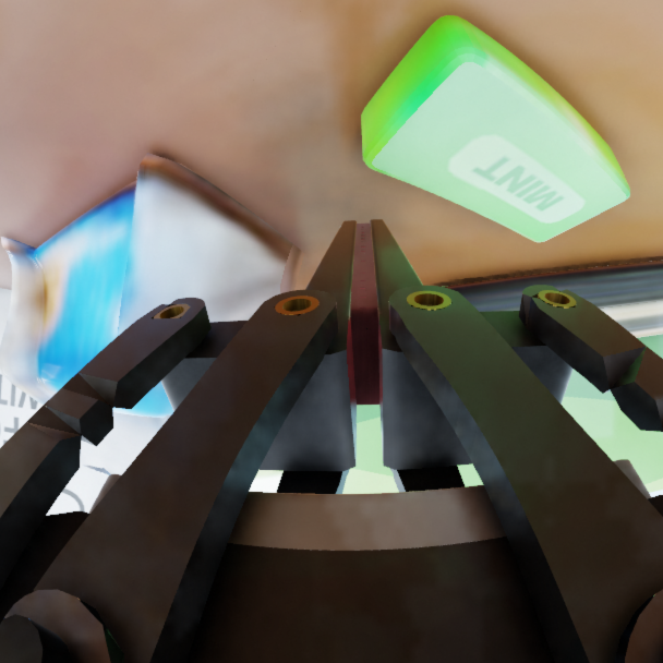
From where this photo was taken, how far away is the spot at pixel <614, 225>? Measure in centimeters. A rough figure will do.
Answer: Approx. 13 centimeters.
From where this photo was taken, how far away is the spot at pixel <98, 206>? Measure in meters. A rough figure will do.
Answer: Approx. 0.12 meters.
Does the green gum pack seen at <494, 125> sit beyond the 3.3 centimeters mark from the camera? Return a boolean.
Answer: True
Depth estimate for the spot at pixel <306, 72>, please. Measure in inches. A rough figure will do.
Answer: Approx. 3 inches.
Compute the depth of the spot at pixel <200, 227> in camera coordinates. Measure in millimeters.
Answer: Approx. 124 millimeters.
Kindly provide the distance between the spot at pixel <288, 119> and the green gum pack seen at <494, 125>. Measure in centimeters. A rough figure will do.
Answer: Approx. 6 centimeters.
